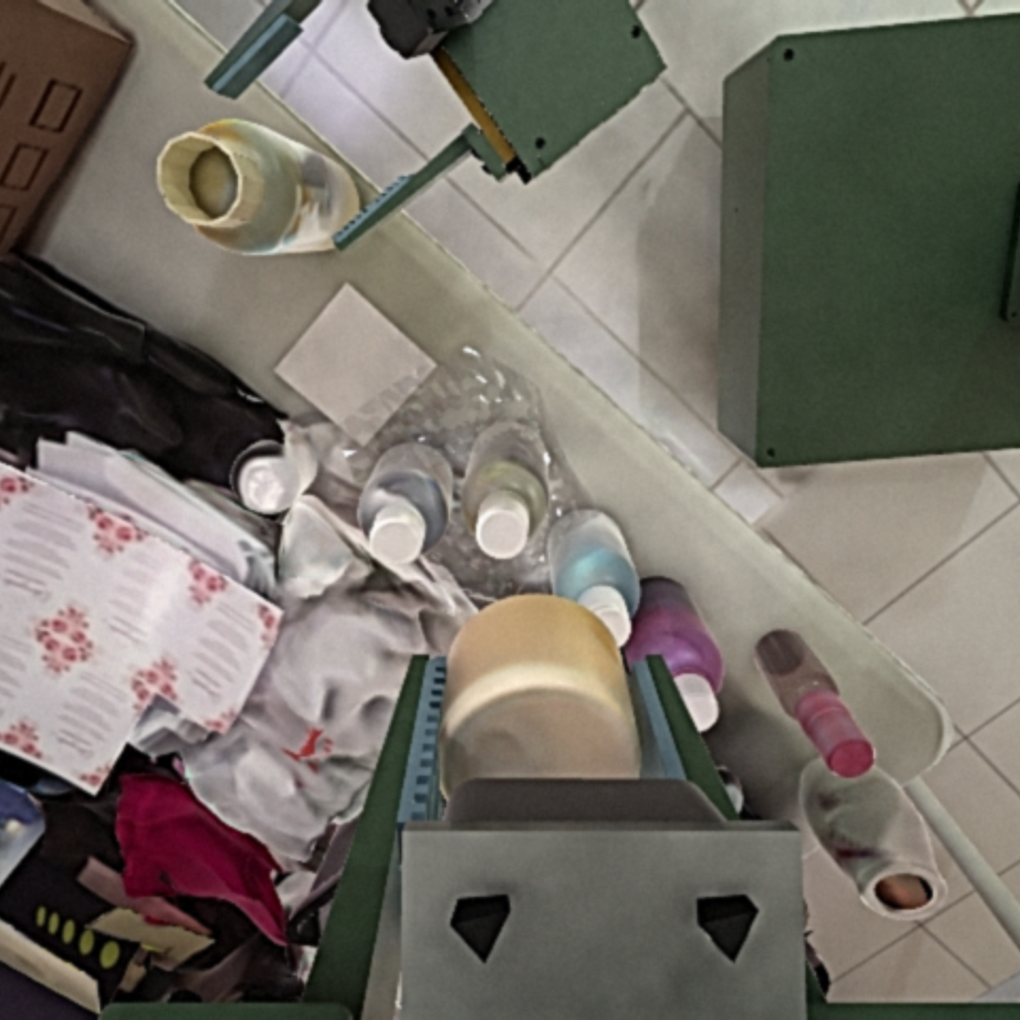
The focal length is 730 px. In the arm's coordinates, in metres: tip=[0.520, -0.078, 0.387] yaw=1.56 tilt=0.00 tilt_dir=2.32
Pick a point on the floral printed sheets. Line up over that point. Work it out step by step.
Floral printed sheets: at (173, 600)
Spot straight below the gripper: (515, 393)
Gap right in the image ≈ -0.227 m
Gap up in the image ≈ -0.130 m
Image right, in the arm's axes = (cos(yaw), sin(yaw)) = (cos(1.56), sin(1.56)) = (0.011, 1.000)
Image up, in the arm's axes = (-sin(yaw), cos(yaw)) = (-1.000, 0.011)
Move = gap right * image right + gap up * image up = -0.227 * (0.011, 1.000) + (-0.130) * (-1.000, 0.011) = (0.128, -0.228) m
New position = tip + move = (0.520, -0.078) + (0.128, -0.228) = (0.648, -0.306) m
Length of the move = sqrt(0.128^2 + (-0.228)^2) = 0.261 m
Already lined up (within 0.02 m)? 0.261 >= 0.02, so no
